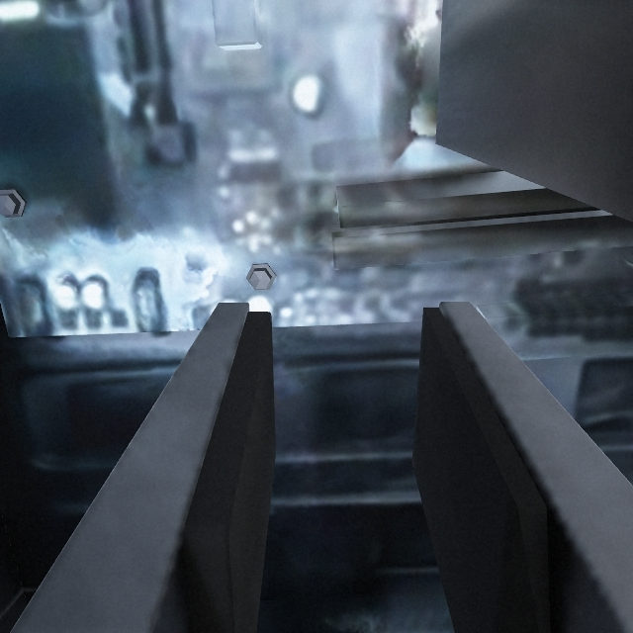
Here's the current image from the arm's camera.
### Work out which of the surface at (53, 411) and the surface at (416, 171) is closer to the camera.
The surface at (416, 171)

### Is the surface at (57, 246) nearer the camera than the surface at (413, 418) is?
Yes

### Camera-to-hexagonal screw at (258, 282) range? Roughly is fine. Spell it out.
Fourteen centimetres

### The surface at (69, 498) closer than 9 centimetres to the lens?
No

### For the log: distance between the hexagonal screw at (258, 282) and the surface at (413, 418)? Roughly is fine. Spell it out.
Six centimetres

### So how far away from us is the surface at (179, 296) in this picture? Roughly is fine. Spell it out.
Fifteen centimetres

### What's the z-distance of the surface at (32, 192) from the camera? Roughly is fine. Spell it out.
Fourteen centimetres

